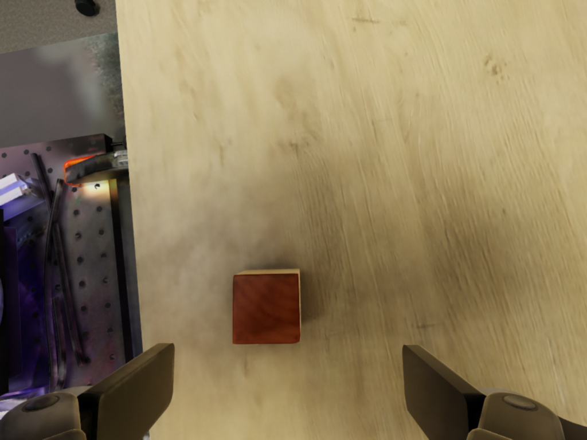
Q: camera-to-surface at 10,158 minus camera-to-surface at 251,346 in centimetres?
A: 10.4 cm
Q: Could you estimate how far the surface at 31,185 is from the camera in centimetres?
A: 27.2 cm
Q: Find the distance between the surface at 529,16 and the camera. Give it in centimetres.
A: 20.7 cm
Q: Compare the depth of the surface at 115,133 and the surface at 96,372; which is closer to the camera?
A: the surface at 96,372
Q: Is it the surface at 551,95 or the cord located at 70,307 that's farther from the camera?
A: the cord located at 70,307
